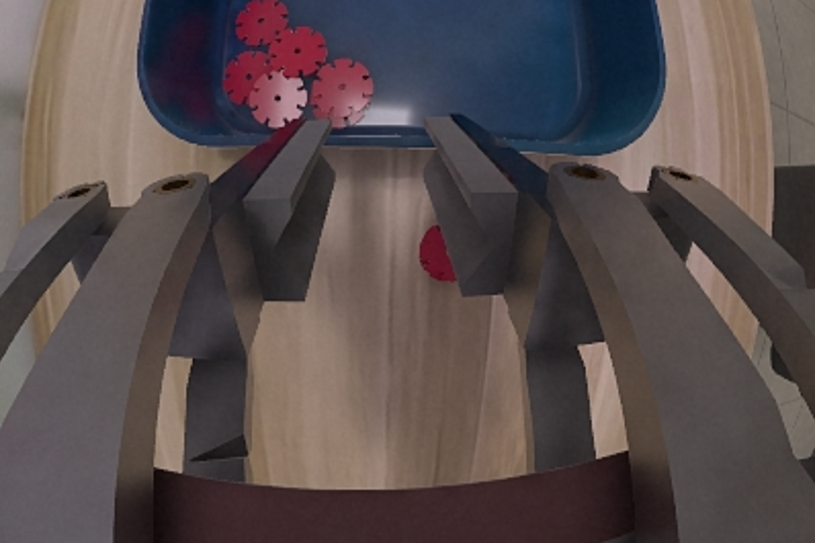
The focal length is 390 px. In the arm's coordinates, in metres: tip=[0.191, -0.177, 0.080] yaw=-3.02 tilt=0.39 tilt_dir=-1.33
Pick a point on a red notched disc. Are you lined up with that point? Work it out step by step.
Red notched disc: at (259, 62)
Where the gripper would land: (387, 169)
Offset right in the picture ≈ -0.071 m
Offset up in the picture ≈ 0.064 m
Picture right, in the arm's axes = (cos(yaw), sin(yaw)) = (cos(-3.02), sin(-3.02)) = (-0.993, -0.121)
Picture up, in the arm's axes = (-sin(yaw), cos(yaw)) = (0.121, -0.993)
Move = offset right × picture right + offset up × picture up = -0.071 × (-0.993, -0.121) + 0.064 × (0.121, -0.993) = (0.078, -0.055) m
Target = tip + move = (0.191, -0.177) + (0.078, -0.055) = (0.269, -0.232) m
Distance to move = √(0.078² + (-0.055)²) = 0.095 m
Lined up (within 0.02 m)? 0.095 ≥ 0.02, so no
